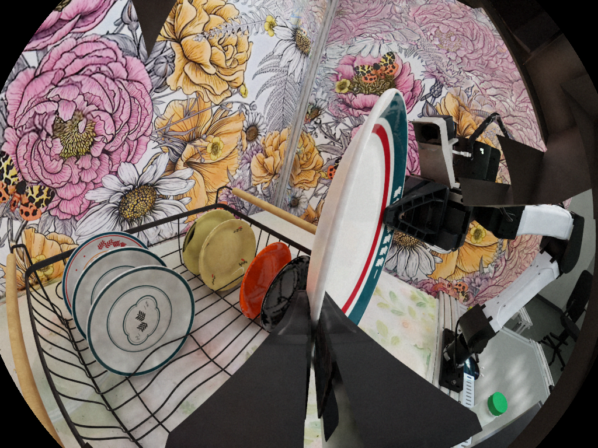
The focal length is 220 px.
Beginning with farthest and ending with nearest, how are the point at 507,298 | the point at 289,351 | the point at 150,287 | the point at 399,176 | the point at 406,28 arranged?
the point at 406,28, the point at 507,298, the point at 150,287, the point at 399,176, the point at 289,351

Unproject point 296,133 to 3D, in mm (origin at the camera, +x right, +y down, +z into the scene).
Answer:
(-10, -341, 797)

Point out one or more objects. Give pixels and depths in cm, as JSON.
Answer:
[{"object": "black wire dish rack", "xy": [288, 218], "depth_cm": 42.4}, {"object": "white plate", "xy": [373, 171], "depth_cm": 14.0}]

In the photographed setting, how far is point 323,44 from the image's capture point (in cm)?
65.5

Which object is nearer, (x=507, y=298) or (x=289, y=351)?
(x=289, y=351)

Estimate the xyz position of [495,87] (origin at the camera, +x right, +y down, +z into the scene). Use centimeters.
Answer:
(60.7, -42.1, 41.0)

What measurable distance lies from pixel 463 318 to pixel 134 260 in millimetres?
628

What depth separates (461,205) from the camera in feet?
0.664

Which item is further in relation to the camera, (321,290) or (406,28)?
(406,28)

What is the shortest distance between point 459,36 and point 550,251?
686 millimetres

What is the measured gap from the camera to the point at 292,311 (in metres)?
0.070

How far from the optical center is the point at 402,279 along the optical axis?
0.746 meters

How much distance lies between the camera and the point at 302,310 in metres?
0.071

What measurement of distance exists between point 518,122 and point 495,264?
0.470m

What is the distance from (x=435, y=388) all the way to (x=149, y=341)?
35.6cm

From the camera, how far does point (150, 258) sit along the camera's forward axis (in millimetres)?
275

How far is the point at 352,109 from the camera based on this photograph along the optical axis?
27.26 inches

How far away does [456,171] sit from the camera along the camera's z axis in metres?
0.251
